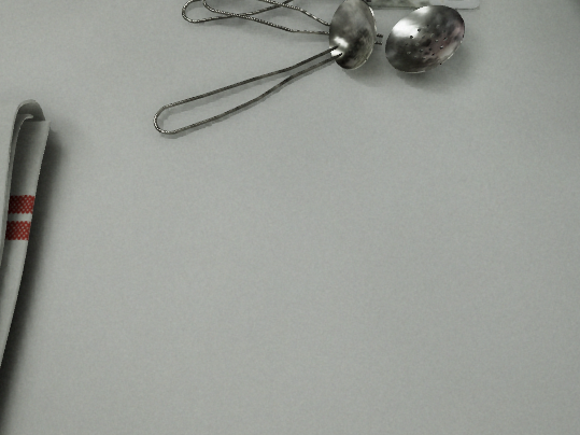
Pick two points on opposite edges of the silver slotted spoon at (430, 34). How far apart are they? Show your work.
Real span ≈ 4.6 cm
Edge pixels: (389, 62), (460, 15)
Apparent span = √((460 − 389)² + (62 − 15)²) = 85 px
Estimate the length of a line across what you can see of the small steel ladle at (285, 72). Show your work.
Real span ≈ 11.7 cm
Edge pixels: (186, 130), (375, 20)
Apparent span = √((375 − 186)² + (130 − 20)²) = 219 px
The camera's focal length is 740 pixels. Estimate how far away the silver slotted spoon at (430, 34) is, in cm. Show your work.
Depth = focal length × real span ÷ apparent span = 740 × 4.6 ÷ 85 = 40.0 cm
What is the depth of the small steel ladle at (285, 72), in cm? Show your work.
Depth = focal length × real span ÷ apparent span = 740 × 11.7 ÷ 219 = 39.5 cm
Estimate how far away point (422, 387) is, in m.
0.322
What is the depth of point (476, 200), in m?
0.369
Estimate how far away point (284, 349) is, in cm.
33.0
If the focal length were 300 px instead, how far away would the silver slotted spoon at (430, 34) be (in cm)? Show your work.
Depth = focal length × real span ÷ apparent span = 300 × 4.6 ÷ 85 = 16.2 cm
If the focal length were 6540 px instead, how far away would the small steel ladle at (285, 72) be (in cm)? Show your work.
Depth = focal length × real span ÷ apparent span = 6540 × 11.7 ÷ 219 = 349.4 cm
